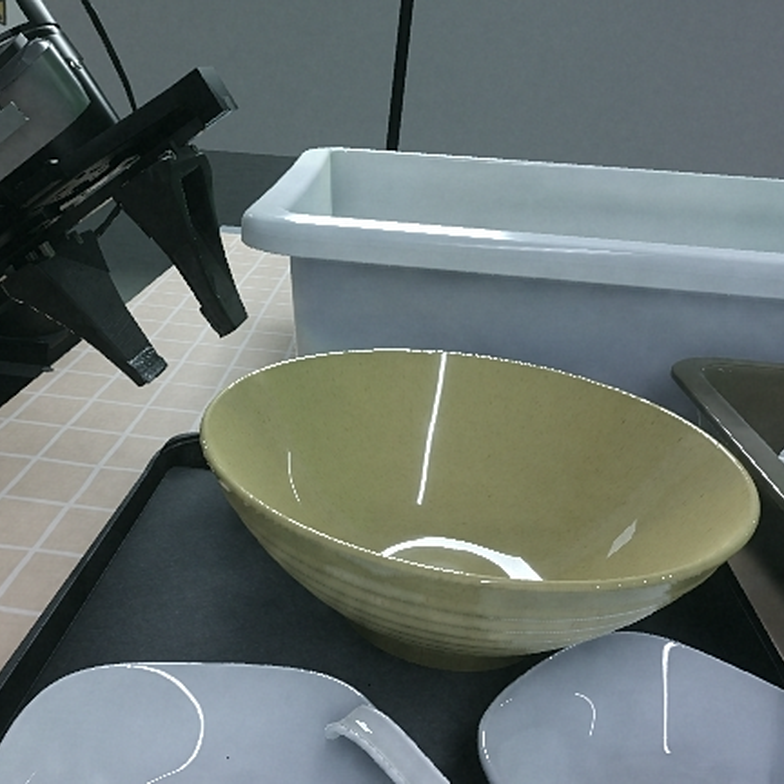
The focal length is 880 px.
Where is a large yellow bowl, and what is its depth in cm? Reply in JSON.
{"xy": [440, 476], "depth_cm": 44.3}
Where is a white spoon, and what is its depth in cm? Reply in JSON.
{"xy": [389, 737], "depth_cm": 26.5}
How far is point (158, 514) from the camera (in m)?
0.45
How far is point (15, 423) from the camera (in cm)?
55.7
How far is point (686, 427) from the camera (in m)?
0.39
